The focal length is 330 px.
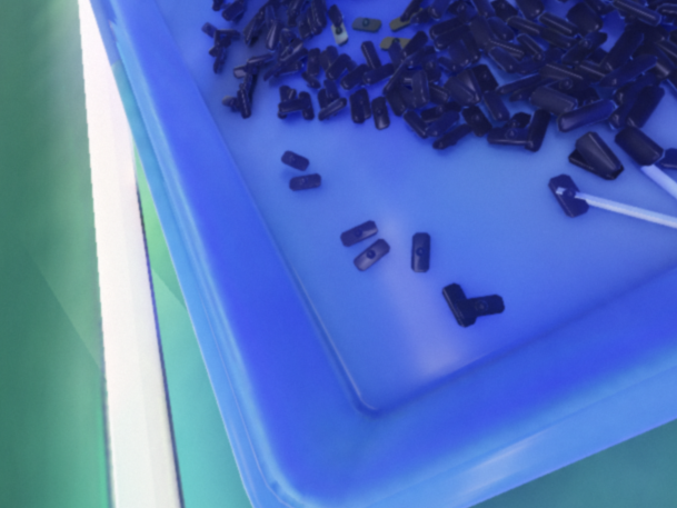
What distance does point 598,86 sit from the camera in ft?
0.468

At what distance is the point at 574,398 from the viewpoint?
0.228ft

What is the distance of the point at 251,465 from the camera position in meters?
0.080

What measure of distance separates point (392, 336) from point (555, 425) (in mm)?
72

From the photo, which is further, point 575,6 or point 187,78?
point 187,78

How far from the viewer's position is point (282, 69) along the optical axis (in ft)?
0.620

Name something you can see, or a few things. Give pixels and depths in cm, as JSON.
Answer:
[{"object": "small dark block", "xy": [676, 157], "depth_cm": 12.5}]

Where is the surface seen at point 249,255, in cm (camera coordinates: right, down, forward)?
(-3.8, 0.1, 13.7)

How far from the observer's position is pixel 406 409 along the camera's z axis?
121mm

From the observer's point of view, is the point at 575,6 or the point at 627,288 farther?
the point at 575,6

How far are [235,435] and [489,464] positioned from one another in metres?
0.058

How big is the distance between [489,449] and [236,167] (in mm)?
171

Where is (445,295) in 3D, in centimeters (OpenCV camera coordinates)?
(4.0, 1.6, 13.2)

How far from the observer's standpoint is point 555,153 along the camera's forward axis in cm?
14.0

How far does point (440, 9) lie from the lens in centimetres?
16.5

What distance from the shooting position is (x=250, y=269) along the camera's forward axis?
0.429 feet

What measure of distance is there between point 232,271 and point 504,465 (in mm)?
94

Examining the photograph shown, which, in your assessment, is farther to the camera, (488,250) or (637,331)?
(488,250)
